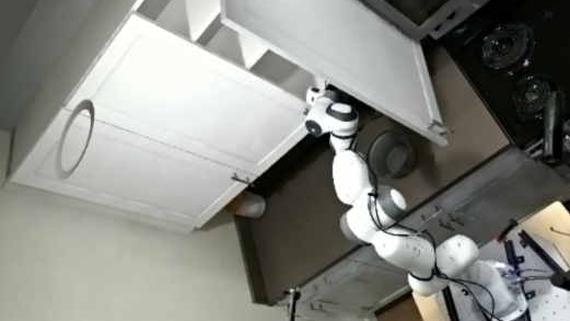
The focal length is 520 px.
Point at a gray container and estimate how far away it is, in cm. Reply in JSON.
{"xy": [386, 145], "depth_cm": 235.0}
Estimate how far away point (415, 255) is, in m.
1.54
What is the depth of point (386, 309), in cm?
319.0
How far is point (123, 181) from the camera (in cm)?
218.0
